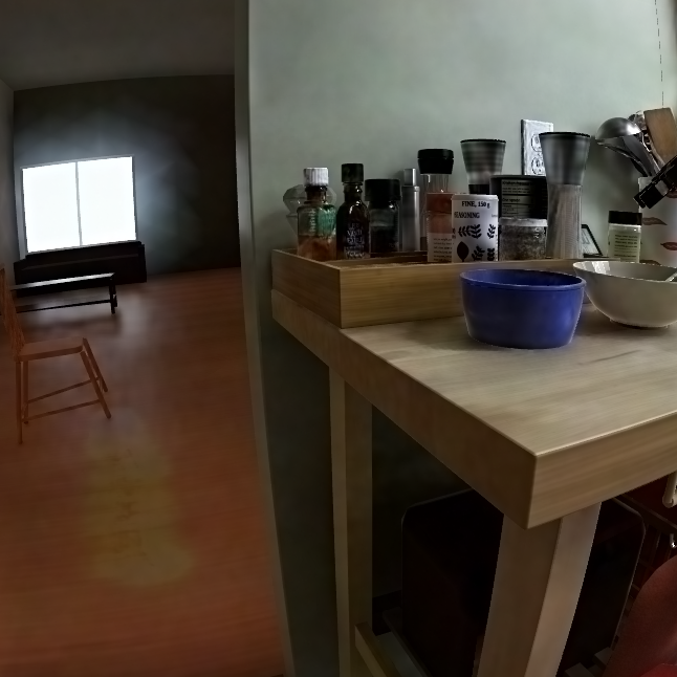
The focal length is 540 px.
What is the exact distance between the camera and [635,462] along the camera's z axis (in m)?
0.26

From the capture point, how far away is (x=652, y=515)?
74.8 centimetres

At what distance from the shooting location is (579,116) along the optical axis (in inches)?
32.83

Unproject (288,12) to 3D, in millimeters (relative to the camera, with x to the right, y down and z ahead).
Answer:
(-71, -445, 642)

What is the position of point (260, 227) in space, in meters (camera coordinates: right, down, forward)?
(-0.104, -0.147, 0.704)

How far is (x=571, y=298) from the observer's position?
0.39 m

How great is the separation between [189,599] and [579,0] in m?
1.70

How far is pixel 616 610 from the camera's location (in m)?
0.66

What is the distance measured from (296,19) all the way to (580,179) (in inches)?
16.92

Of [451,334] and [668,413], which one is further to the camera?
[451,334]

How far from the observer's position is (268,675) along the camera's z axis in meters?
1.09

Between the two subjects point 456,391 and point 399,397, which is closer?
point 456,391

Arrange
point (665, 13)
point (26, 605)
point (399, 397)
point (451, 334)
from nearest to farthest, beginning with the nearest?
point (399, 397) → point (451, 334) → point (665, 13) → point (26, 605)

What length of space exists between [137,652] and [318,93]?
4.273 ft

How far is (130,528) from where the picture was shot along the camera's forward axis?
5.561ft

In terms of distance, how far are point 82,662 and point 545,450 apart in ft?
4.46

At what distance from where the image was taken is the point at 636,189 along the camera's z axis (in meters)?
0.92
